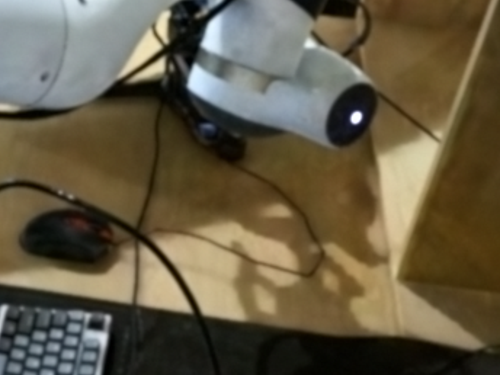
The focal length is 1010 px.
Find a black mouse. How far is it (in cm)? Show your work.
Pixel: (44, 234)
Endpoints: (23, 228), (111, 240)
Size in pixels = √((111 − 23)² + (240 − 228)²) = 89 px
Real size ≈ 11.5 cm
Distance = focal length × real size / size in pixels = 1010 × 11.5 / 89 = 130.5 cm
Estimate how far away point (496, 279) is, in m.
1.27
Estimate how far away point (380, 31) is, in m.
1.72
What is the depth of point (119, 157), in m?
1.45
